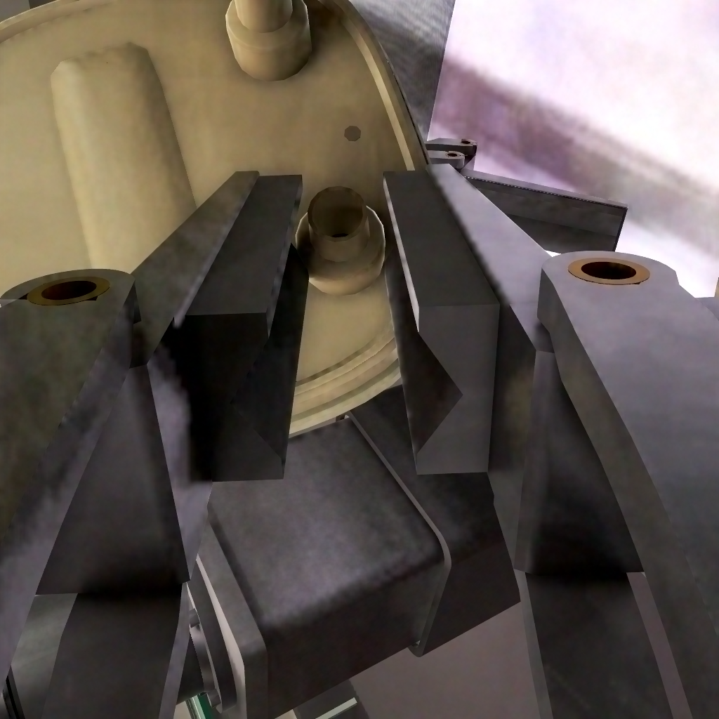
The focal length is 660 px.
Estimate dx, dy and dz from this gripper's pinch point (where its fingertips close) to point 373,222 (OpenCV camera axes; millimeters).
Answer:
(5, -1, 2)

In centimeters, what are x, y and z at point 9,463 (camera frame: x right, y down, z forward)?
(-1.6, 0.5, 3.1)

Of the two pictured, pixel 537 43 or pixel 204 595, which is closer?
pixel 537 43

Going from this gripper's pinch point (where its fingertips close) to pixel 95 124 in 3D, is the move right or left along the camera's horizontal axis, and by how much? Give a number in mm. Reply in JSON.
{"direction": "left", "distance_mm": 51}

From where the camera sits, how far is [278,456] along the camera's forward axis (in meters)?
0.068

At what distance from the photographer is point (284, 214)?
92mm

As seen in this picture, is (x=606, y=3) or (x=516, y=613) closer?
(x=606, y=3)

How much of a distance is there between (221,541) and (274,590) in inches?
1.94

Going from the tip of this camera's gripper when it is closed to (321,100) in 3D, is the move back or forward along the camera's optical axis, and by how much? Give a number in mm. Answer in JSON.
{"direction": "forward", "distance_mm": 18}

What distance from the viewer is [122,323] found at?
4.7cm

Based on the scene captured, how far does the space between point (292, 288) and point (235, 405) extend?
0.139 ft

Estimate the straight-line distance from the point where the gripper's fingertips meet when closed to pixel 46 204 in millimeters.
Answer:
62

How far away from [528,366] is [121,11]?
0.134 m

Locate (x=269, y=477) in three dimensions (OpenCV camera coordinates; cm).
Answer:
(-0.9, 1.3, 7.0)

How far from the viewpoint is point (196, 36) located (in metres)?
0.140

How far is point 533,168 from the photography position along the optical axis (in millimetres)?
320

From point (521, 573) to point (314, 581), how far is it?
0.371 m

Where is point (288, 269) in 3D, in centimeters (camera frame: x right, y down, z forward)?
(-1.2, -1.5, 10.9)

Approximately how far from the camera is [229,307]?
0.205ft

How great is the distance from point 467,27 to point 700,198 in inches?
6.11

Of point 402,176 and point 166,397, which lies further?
point 402,176

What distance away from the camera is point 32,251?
0.427 ft

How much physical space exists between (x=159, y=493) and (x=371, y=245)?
0.242 feet

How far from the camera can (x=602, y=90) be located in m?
0.274

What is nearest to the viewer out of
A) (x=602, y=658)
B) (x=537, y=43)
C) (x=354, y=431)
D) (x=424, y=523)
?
(x=602, y=658)

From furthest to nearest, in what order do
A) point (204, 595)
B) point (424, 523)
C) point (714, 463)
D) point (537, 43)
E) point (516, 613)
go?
point (516, 613) → point (424, 523) → point (204, 595) → point (537, 43) → point (714, 463)

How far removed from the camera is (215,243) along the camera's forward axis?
0.256 ft
